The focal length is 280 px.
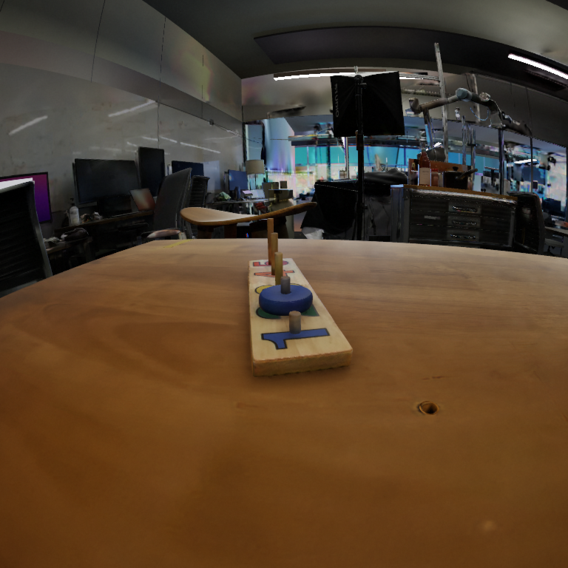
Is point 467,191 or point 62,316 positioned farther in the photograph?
point 467,191

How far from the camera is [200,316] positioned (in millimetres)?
218

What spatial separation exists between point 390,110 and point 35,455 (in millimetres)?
1549

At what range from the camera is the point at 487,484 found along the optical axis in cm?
6.4

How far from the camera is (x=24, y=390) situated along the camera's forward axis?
0.11 metres

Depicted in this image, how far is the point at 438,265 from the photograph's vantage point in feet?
1.14

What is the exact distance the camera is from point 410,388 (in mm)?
125

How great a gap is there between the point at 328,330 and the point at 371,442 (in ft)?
0.26

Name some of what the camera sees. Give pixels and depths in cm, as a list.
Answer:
- chair [178,200]: 174.6 cm
- wooden holder [315,329]: 16.7 cm
- stool [205,229]: 76.6 cm

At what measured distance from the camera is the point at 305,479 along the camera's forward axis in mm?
82

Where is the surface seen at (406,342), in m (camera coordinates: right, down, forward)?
(0.079, 0.038, 0.168)

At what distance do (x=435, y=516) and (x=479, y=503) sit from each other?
0.058 ft

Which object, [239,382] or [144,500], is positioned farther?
[239,382]

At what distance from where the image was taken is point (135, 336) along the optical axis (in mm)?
184

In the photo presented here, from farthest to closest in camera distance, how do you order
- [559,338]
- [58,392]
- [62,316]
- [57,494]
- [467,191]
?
[467,191] > [62,316] > [559,338] > [58,392] > [57,494]

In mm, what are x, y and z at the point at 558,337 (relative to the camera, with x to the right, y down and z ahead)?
(216, 42, 143)

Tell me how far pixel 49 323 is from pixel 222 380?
0.20m

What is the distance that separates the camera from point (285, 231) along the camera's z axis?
858mm
